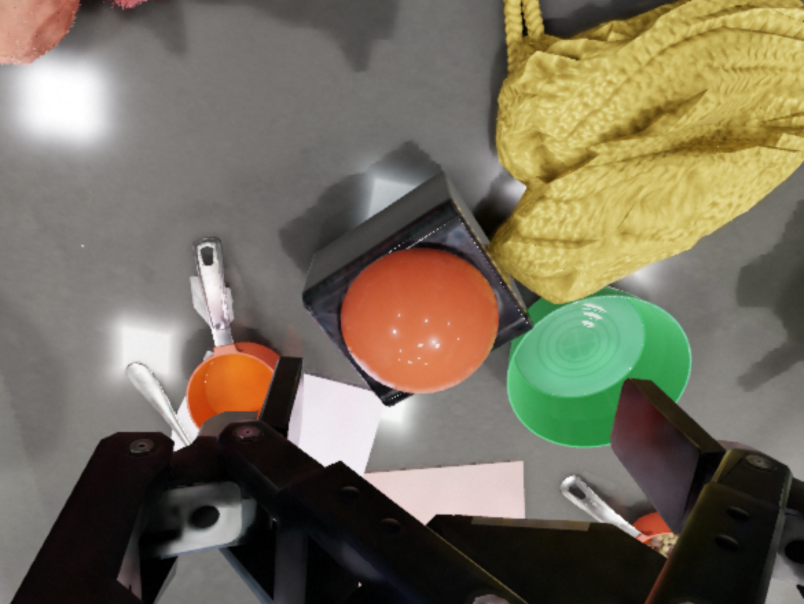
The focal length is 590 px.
<question>With depth held fixed, what translation aligns the gripper with the yellow cloth at <601, 114>?
[a] 10.4 centimeters right, then 7.1 centimeters down
[b] 10.4 centimeters left, then 7.1 centimeters down
[c] 10.4 centimeters right, then 7.1 centimeters up
[d] 10.4 centimeters left, then 7.1 centimeters up</question>
<answer>c</answer>
<question>What forward advance puts the fingertips level with the yellow cloth at <601, 114>?
[a] 8.3 centimeters
[b] 18.0 centimeters</question>
<answer>b</answer>
<question>How big is the gap between the gripper tips and the black box at <412, 279>?
[a] 4.4 centimeters
[b] 13.7 centimeters
[c] 7.8 centimeters
[d] 2.5 centimeters</question>
<answer>b</answer>
<question>What's the fingertip-to-target distance if the target is the point at <325, 313>?
[a] 62.5 centimeters
[b] 18.0 centimeters
[c] 27.3 centimeters
[d] 41.3 centimeters</question>
<answer>b</answer>
<question>L/R offset to the point at <608, 340> from the tips?
[a] 15.2 centimeters right
[b] 15.2 centimeters left</question>
<answer>a</answer>
